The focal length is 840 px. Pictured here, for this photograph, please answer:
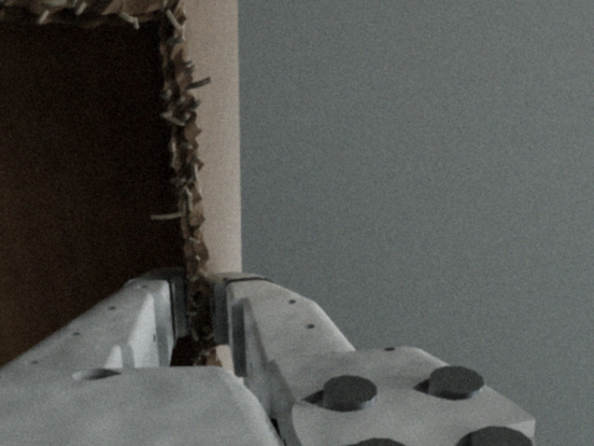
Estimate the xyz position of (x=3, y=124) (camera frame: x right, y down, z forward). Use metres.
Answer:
(-0.061, -0.020, 0.173)

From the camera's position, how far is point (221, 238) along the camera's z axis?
0.518 feet

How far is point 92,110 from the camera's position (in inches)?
6.68

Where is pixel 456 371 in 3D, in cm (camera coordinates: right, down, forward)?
(1.4, 1.3, 7.7)

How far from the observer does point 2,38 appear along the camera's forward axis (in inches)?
6.29

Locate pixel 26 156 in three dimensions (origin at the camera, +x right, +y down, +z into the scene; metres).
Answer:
(-0.058, -0.014, 0.179)

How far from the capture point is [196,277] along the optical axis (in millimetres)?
141

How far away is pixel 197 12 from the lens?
0.120m

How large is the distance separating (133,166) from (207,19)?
0.058 metres

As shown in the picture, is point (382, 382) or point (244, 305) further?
point (244, 305)

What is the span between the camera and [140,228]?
0.190 metres

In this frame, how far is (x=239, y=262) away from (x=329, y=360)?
114 mm

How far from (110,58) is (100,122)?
0.015 m

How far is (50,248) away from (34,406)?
0.128 m

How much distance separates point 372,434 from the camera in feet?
0.224

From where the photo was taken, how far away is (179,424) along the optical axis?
0.070 m

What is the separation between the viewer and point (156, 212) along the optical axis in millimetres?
187
